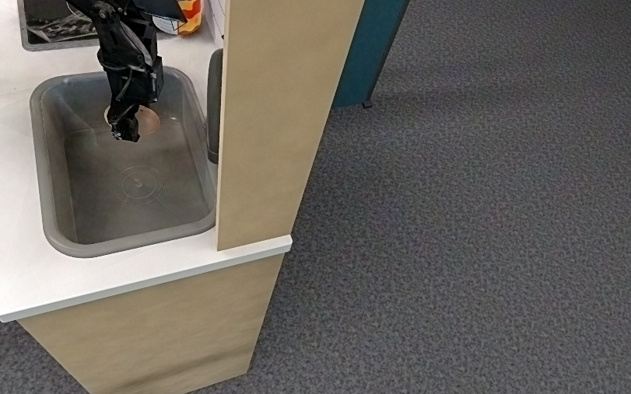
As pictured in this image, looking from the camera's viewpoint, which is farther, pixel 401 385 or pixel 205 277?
pixel 401 385

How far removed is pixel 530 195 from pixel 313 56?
1.355 m

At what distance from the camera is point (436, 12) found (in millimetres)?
1916

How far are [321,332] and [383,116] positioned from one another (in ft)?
2.450

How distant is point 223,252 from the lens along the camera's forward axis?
1.594 ft

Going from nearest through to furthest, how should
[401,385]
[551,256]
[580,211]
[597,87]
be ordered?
1. [401,385]
2. [551,256]
3. [580,211]
4. [597,87]

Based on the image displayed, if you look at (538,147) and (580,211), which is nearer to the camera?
(580,211)

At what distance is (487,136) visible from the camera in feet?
5.202

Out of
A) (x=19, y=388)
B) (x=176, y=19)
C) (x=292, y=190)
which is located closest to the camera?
(x=292, y=190)

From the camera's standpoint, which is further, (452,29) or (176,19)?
(452,29)

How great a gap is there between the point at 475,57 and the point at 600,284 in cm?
91.0

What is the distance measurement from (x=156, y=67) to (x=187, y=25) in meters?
0.183

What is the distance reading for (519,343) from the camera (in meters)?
1.203

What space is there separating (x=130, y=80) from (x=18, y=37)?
227mm

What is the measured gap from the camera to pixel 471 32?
188.6 centimetres

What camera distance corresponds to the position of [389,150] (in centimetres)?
146.9

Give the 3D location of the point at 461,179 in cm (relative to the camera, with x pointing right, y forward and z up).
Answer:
(44.3, 146.1, 5.2)

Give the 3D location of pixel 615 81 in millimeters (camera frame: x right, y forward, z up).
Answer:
(1171, 1893, 453)

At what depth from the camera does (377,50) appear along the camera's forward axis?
1.362 metres

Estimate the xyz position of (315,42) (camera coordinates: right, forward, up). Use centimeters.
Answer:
(0.0, 29.0, 9.4)

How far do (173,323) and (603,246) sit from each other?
1.315 m

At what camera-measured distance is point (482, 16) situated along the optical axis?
6.429 ft

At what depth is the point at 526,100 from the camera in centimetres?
172.4
